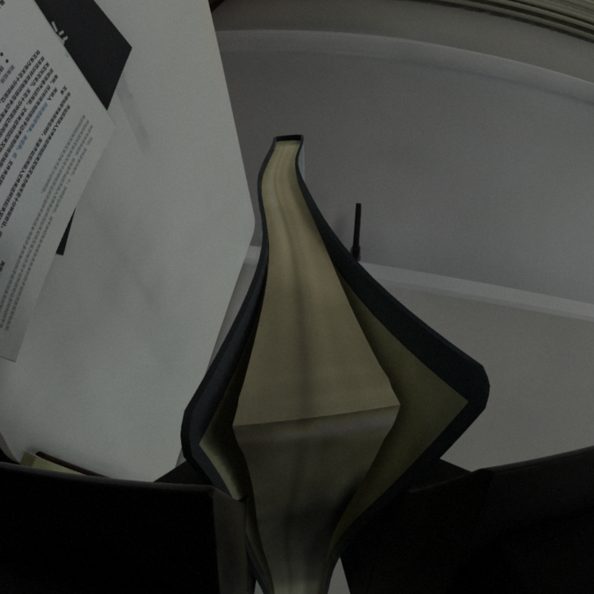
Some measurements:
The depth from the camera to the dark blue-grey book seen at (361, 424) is 2 inches.
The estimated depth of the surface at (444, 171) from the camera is 45 inches.
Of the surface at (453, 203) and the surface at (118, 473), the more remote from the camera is the surface at (453, 203).
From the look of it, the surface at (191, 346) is 26 inches from the camera.
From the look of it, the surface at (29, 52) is 7 inches from the camera.
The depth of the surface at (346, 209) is 42 inches.
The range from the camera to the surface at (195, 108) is 20 inches.
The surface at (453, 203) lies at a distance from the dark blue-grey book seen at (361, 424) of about 45 inches.
